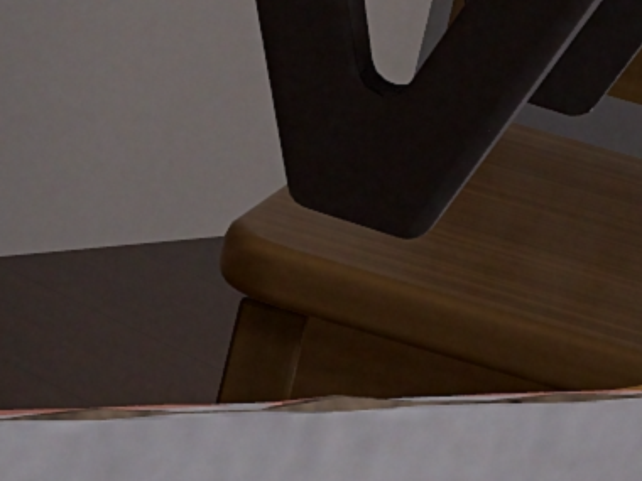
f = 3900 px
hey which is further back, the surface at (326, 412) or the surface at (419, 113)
surface at (419, 113)
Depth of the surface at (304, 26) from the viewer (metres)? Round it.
0.39
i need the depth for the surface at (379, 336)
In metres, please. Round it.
1.90
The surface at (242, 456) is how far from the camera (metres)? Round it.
0.24
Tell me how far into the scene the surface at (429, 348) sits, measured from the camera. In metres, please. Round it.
1.89
